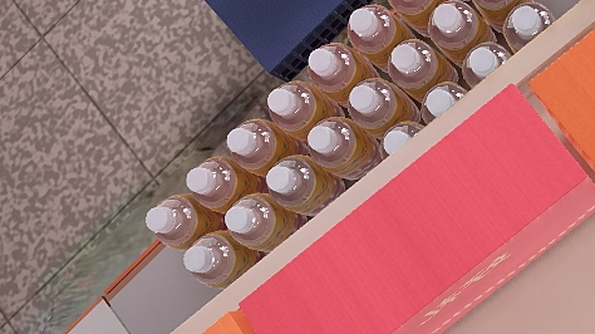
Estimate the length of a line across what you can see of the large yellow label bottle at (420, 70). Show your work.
Real size: about 7.1 cm
Edge pixels: (403, 90), (438, 51)
Size in the image = sqrt((438 - 403)^2 + (90 - 51)^2) = 52 px
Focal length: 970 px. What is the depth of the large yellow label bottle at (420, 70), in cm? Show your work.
Distance from the camera = focal length * real size / size in the image = 970 * 7.1 / 52 = 132.4 cm
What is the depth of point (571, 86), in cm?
87.0
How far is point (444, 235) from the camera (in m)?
0.871
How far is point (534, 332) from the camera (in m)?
1.156
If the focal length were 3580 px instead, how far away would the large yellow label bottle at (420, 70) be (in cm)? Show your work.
Distance from the camera = focal length * real size / size in the image = 3580 * 7.1 / 52 = 488.8 cm
